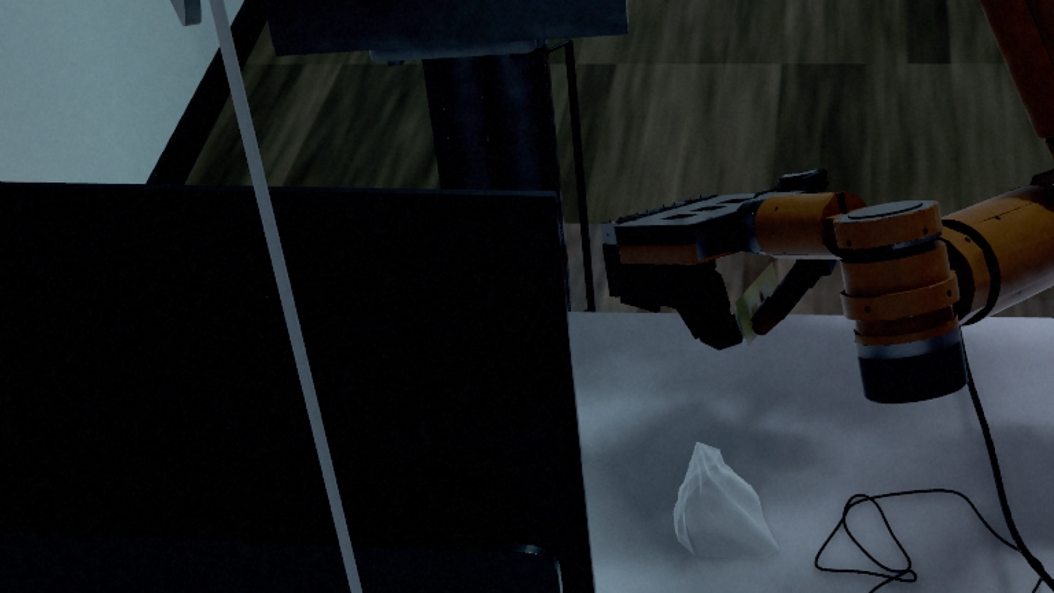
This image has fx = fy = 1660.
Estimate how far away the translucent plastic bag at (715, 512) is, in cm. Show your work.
True span ≈ 9.7 cm
Endpoints: (693, 453), (733, 557)
Apparent span = √((733 - 693)² + (557 - 453)²) = 111 px
Distance = focal length × true span / apparent span = 1660 × 9.7 / 111 = 145.1 cm
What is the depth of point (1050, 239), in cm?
130.6
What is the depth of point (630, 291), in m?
1.46
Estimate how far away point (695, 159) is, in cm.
332.9
